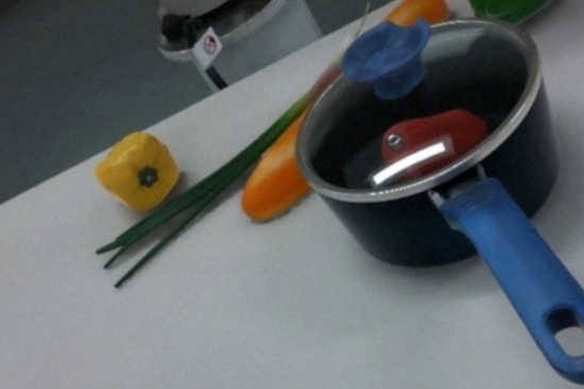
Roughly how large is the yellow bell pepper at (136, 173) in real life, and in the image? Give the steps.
Real span ≈ 7.1 cm
Edges: (116, 197), (164, 143)
Apparent span = √((164 - 116)² + (197 - 143)²) = 72 px
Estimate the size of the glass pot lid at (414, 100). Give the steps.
Real span ≈ 17.2 cm
Edges: (296, 160), (534, 41)
Apparent span = √((534 - 296)² + (160 - 41)²) = 266 px
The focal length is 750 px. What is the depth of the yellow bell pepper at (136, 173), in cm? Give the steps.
Distance from the camera = focal length × real span / apparent span = 750 × 7.1 / 72 = 74.0 cm
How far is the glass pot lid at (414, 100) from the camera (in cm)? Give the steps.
Distance from the camera = focal length × real span / apparent span = 750 × 17.2 / 266 = 48.5 cm
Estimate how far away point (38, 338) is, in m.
0.71
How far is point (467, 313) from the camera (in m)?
0.48
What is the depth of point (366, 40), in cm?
49.6
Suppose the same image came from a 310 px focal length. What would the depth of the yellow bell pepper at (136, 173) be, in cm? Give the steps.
Distance from the camera = focal length × real span / apparent span = 310 × 7.1 / 72 = 30.6 cm
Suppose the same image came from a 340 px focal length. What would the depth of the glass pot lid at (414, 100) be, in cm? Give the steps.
Distance from the camera = focal length × real span / apparent span = 340 × 17.2 / 266 = 22.0 cm
